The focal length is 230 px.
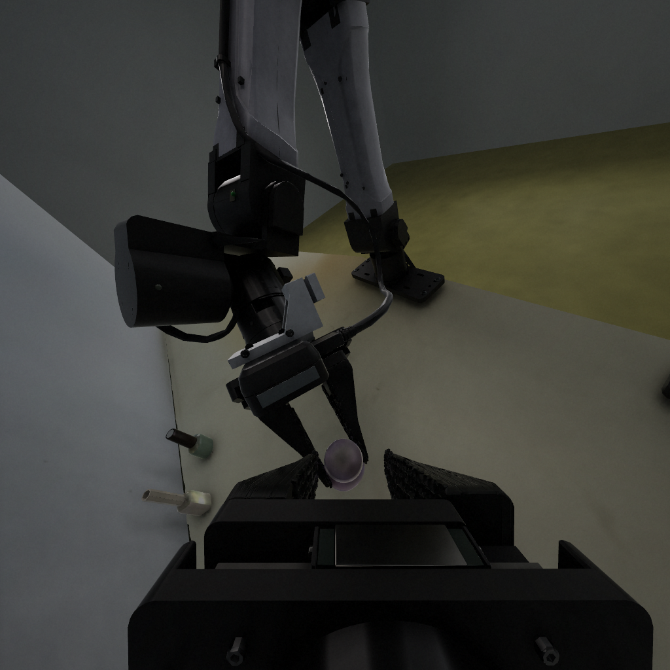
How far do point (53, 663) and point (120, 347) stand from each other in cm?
47.7

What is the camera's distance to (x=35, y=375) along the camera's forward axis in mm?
292

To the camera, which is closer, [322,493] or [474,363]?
[322,493]

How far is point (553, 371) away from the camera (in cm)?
26.7

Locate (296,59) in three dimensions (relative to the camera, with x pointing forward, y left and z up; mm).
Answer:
(196, 33, 238)

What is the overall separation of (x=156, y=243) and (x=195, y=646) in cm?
18.0

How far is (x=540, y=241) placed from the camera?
4.549ft

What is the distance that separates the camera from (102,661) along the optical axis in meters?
0.173

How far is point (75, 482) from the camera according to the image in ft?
0.796

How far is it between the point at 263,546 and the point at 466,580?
4.9 cm

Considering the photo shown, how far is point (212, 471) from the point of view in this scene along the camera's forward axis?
0.353m

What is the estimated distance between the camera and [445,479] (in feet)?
0.266

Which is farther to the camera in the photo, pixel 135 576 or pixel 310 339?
pixel 135 576

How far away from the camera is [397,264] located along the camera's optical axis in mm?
419

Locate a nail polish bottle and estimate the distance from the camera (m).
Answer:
[187,500], 0.293 m

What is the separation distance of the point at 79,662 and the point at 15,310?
438mm

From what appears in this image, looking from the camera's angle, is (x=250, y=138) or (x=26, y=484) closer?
(x=250, y=138)

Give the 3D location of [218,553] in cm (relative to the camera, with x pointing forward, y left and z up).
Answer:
(6.1, 3.1, -5.8)
